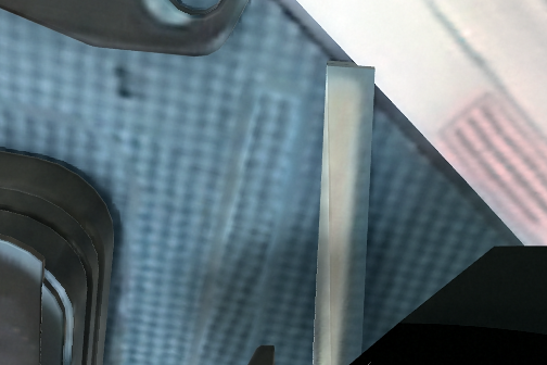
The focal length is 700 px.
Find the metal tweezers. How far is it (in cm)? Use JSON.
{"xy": [347, 83], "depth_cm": 12.4}
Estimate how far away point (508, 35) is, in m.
0.120
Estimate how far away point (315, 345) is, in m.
0.164
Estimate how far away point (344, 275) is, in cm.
14.8
